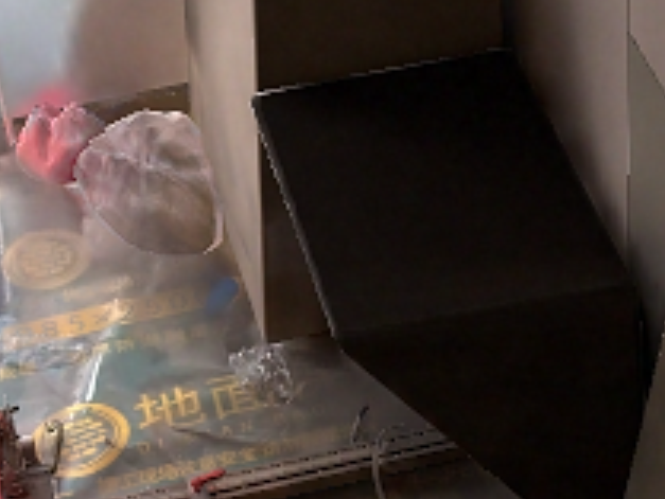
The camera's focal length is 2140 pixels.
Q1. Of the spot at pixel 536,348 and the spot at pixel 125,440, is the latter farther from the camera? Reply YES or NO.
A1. YES

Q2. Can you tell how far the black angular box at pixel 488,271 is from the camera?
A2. It's roughly 307 cm from the lens.

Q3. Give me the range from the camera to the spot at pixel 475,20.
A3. 346 cm, roughly.

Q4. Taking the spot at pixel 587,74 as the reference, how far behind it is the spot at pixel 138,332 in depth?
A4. 68 cm behind.

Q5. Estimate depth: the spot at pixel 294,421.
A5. About 364 cm from the camera.

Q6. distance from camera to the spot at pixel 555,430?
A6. It's about 314 cm away.

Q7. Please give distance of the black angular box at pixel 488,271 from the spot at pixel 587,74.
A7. That's roughly 34 cm.

